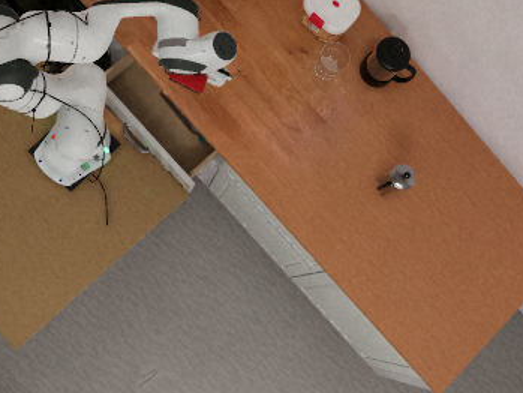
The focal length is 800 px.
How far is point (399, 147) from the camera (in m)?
2.437
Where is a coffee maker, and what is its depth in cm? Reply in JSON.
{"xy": [370, 65], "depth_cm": 235.0}
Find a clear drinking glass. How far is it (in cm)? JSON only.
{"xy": [331, 62], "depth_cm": 240.8}
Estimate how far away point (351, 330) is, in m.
2.759
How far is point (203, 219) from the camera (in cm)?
302.4
